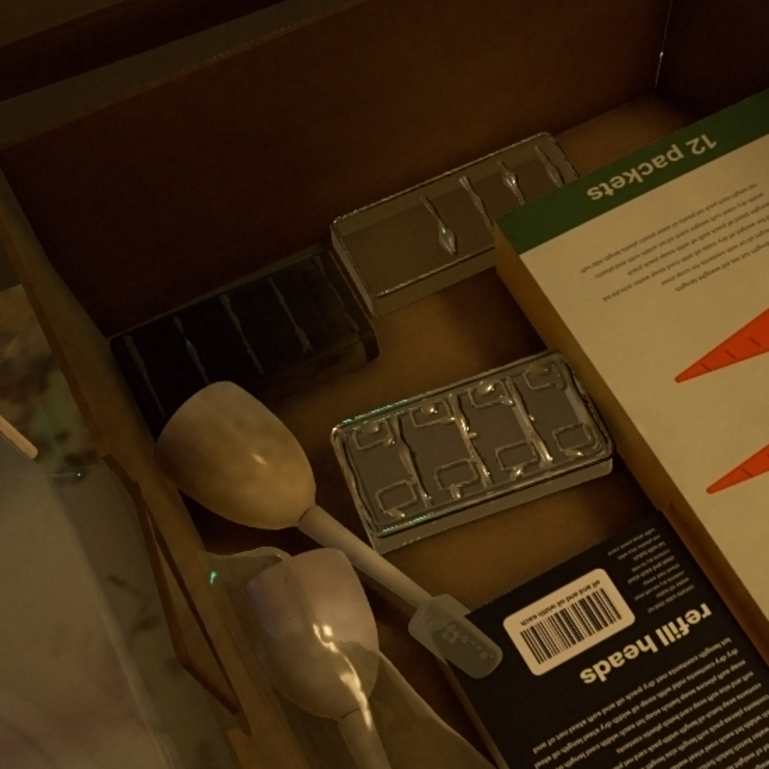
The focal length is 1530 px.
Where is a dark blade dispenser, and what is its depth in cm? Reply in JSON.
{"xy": [231, 333], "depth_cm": 49.5}
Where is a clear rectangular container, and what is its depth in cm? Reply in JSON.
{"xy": [435, 235], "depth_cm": 52.0}
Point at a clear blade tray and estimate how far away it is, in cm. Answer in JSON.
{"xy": [393, 477], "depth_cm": 47.1}
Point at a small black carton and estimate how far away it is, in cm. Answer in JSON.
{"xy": [606, 761], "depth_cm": 42.4}
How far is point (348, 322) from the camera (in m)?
0.50
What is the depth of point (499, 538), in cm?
47.8
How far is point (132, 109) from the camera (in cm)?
44.1
